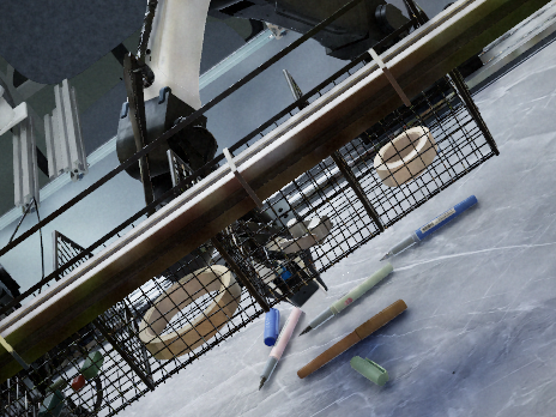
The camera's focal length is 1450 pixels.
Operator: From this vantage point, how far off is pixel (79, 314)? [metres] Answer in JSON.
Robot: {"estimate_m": 1.03}
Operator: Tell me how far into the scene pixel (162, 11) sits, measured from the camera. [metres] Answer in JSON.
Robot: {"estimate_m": 1.48}
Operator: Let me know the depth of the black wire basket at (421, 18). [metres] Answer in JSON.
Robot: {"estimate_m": 1.02}
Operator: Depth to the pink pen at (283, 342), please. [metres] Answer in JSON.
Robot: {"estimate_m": 1.58}
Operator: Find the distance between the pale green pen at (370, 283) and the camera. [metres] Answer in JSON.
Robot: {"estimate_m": 1.57}
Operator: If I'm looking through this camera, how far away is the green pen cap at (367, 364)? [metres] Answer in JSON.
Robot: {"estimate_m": 1.45}
